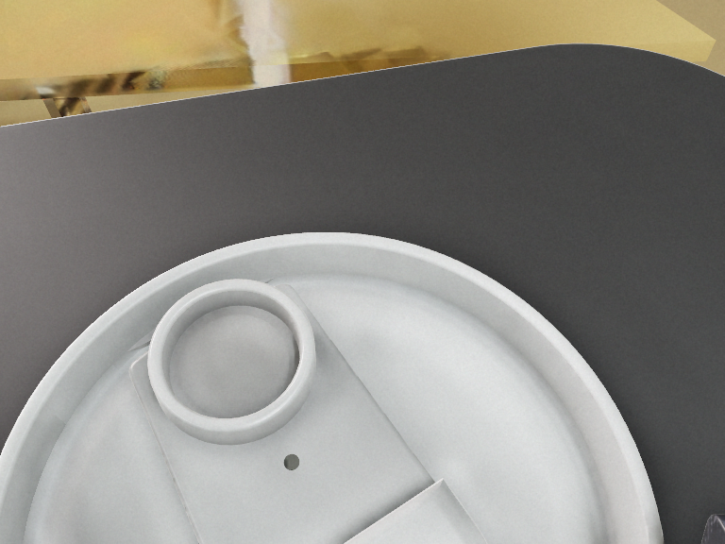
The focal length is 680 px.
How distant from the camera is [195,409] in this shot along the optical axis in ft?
0.316

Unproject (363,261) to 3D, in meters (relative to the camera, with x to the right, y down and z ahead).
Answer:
(0.000, -0.002, 0.110)

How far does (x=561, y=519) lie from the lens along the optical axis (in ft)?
0.312

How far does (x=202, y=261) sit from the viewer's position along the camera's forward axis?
0.338ft

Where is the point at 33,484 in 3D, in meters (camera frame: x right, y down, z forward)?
(-0.045, 0.029, 0.092)

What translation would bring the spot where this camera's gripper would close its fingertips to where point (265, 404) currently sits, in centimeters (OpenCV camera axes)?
(-1.1, -1.1, 0.3)

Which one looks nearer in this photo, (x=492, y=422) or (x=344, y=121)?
(x=492, y=422)

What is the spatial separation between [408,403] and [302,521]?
0.077 ft

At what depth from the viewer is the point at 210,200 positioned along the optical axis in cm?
14.2

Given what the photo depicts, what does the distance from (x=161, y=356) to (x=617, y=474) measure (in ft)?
0.216

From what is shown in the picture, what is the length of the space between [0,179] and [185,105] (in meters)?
0.043

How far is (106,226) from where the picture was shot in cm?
13.8

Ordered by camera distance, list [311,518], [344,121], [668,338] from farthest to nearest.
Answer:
[344,121]
[668,338]
[311,518]

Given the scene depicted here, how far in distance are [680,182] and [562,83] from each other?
38 millimetres

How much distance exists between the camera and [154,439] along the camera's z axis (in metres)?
0.097

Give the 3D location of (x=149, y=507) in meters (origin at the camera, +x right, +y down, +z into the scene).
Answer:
(-0.029, 0.032, 0.092)

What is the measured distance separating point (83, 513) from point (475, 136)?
0.108m

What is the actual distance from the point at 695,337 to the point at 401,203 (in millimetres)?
61

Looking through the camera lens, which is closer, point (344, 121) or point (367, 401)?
point (367, 401)

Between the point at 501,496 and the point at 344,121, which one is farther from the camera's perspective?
the point at 344,121

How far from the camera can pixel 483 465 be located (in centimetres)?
9.8

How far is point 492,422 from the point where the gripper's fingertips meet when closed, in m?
0.025

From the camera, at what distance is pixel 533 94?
160mm

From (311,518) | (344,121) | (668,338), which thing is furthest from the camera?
(344,121)

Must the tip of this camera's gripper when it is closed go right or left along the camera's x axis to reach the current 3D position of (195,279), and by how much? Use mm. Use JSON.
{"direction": "left", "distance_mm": 22}

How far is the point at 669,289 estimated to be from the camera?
12.7cm
